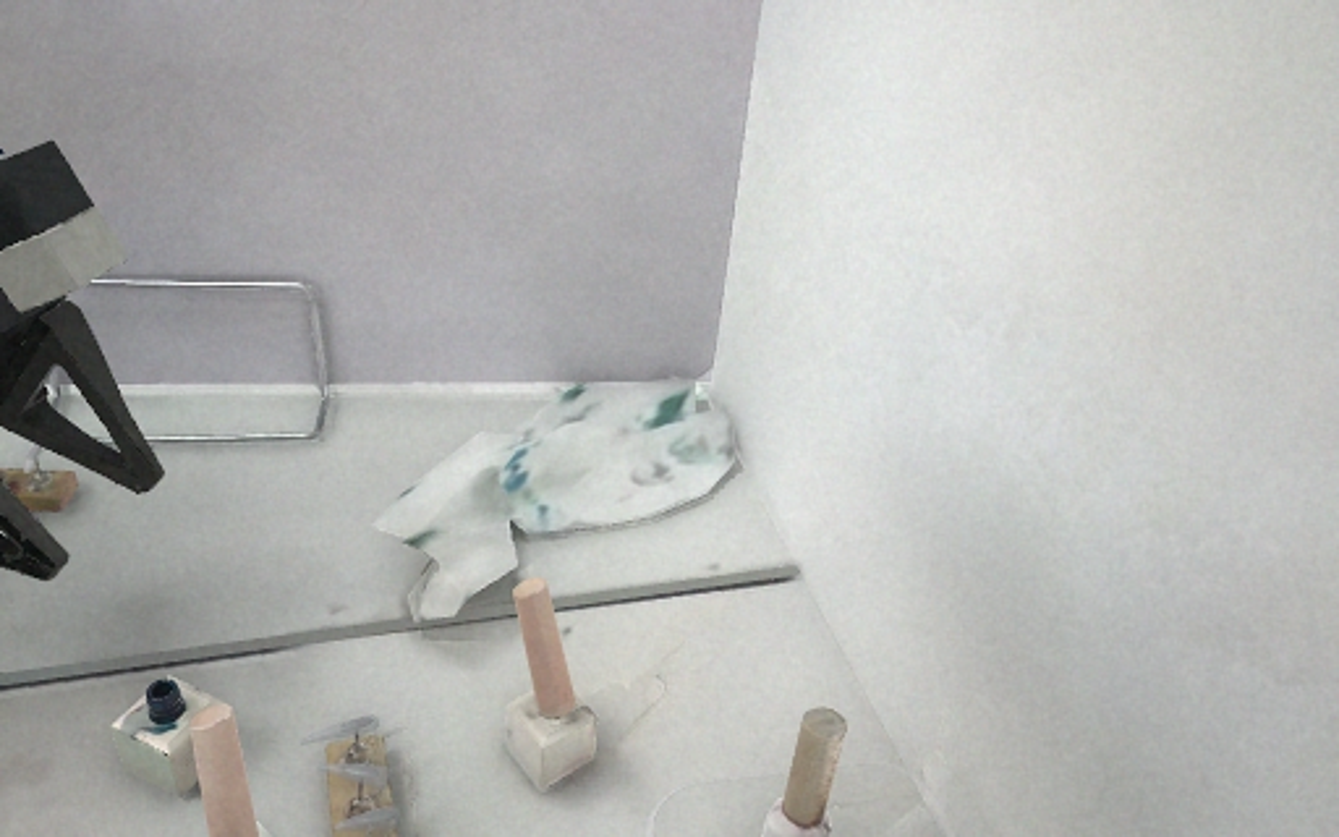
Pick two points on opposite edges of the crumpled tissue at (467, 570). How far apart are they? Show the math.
Physical span ≈ 4.8 cm
Edge pixels: (418, 578), (517, 562)
Apparent span = √((517 − 418)² + (578 − 562)²) = 100 px
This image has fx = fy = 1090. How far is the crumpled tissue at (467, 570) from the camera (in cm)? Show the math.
Depth = focal length × physical span / apparent span = 1090 × 4.8 / 100 = 52.3 cm
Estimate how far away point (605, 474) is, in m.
0.596
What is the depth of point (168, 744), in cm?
41.2
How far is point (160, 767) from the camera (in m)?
0.417
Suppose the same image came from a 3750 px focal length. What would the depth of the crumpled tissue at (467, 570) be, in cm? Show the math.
Depth = focal length × physical span / apparent span = 3750 × 4.8 / 100 = 180.0 cm
